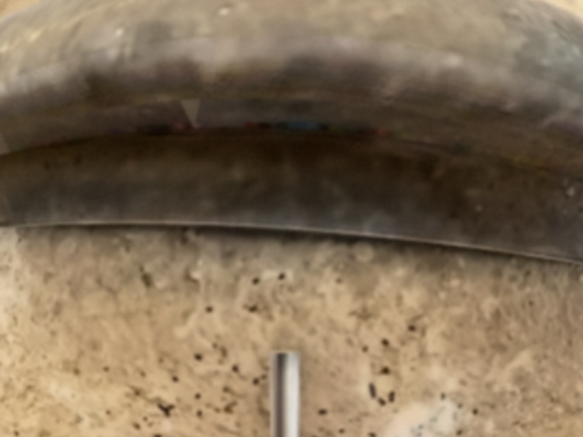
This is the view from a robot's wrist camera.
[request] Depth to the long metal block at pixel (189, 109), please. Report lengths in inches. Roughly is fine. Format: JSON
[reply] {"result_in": 6}
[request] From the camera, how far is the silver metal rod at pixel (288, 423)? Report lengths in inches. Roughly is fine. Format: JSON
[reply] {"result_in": 5}
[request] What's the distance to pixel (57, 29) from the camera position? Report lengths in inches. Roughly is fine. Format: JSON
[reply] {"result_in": 4}
